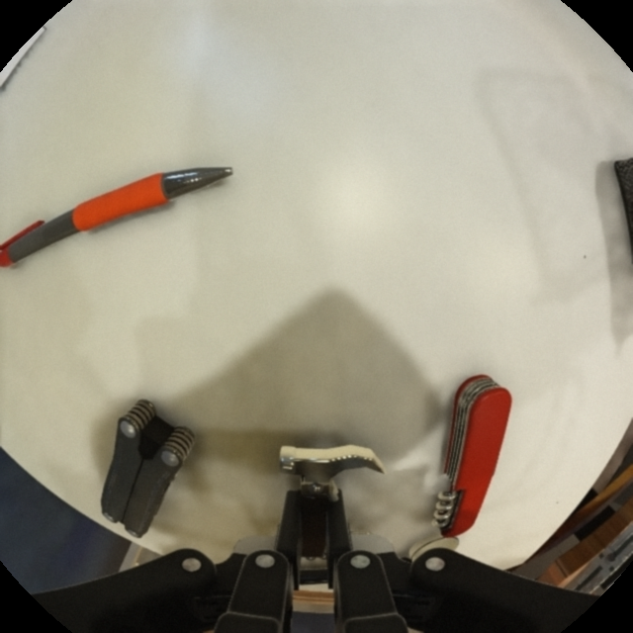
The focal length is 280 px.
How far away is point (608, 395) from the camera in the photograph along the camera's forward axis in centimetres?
10.1

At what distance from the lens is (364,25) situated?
62 millimetres

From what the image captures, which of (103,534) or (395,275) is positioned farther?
(103,534)

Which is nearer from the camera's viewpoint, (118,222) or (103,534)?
(118,222)

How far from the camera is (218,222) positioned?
0.08m

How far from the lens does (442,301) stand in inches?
3.37

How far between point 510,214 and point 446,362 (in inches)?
2.40

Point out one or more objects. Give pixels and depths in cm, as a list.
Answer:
- small hammer multitool (316, 489): 7.8 cm
- red pocket knife (478, 401): 7.8 cm
- red gray pen (133, 197): 6.7 cm

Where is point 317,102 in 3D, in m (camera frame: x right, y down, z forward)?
(0.000, -0.070, 0.071)

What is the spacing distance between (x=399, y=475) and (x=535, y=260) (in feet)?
0.34

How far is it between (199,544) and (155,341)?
5.11 inches

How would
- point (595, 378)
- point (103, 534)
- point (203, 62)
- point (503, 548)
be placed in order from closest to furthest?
point (203, 62) → point (595, 378) → point (503, 548) → point (103, 534)

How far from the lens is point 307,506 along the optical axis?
7.9 centimetres

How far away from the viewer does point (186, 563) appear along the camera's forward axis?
0.142 ft

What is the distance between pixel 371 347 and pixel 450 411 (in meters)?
0.04

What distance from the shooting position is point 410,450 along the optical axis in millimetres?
98

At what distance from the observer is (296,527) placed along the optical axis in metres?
0.07

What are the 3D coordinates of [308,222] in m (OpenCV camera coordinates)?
(-0.003, -0.029, 0.080)
